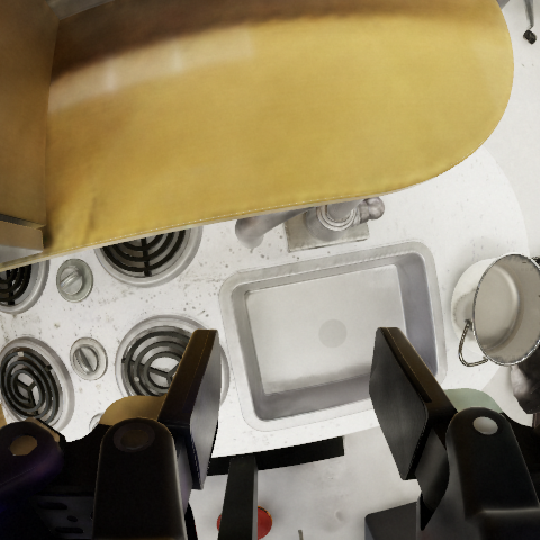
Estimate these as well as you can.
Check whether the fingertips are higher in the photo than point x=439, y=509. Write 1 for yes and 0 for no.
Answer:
1
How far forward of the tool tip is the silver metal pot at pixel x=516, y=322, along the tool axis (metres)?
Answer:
around 0.250 m
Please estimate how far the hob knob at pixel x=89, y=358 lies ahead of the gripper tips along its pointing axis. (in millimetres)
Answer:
around 222 mm
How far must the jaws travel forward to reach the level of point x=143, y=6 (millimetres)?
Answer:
around 80 mm
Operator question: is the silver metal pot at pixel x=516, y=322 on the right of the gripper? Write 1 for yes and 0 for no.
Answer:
1
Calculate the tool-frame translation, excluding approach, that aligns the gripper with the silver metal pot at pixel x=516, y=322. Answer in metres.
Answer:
0.319 m right, then 0.125 m down
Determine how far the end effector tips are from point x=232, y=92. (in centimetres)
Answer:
around 10.6 cm
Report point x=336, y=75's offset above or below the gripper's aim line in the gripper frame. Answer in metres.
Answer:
0.093 m up
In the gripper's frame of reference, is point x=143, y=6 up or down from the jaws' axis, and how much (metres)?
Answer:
0.140 m up
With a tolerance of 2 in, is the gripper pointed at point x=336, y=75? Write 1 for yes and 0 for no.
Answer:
0
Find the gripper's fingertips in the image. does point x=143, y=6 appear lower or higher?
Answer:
higher
